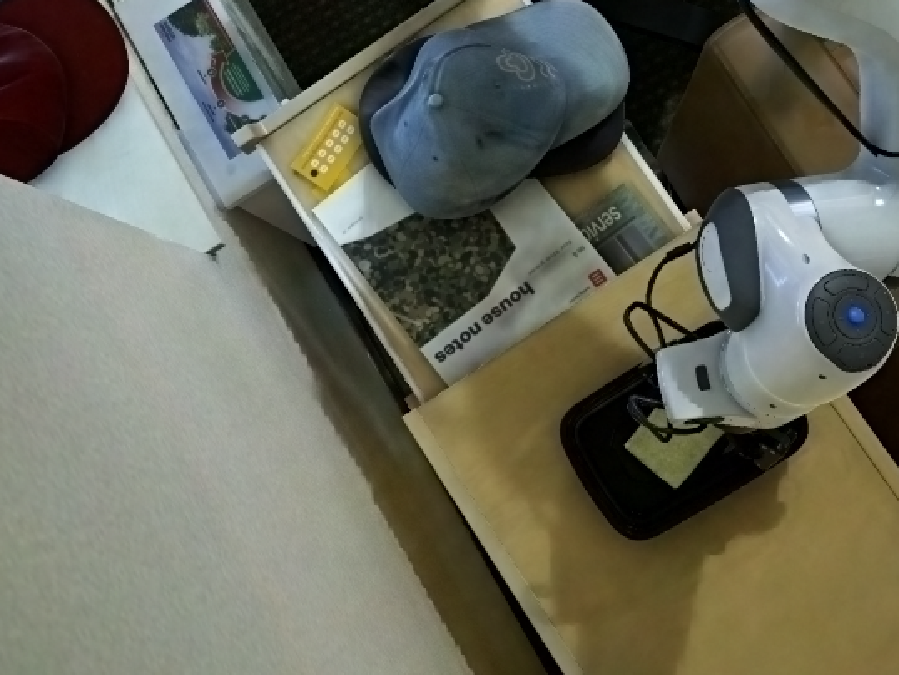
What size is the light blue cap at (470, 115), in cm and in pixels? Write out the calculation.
Physical size ~ 28.7 cm
Edge pixels: (391, 179), (598, 13)
Apparent size = sqrt((598 - 391)**2 + (179 - 13)**2) = 265 px
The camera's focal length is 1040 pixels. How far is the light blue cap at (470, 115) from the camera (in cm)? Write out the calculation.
Distance from the camera = focal length * physical size / apparent size = 1040 * 28.7 / 265 = 112.6 cm
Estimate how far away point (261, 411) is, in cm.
96.6
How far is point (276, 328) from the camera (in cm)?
121.8
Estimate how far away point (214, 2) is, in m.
1.303
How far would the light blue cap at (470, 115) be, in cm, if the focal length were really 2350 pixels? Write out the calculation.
Distance from the camera = focal length * physical size / apparent size = 2350 * 28.7 / 265 = 254.5 cm
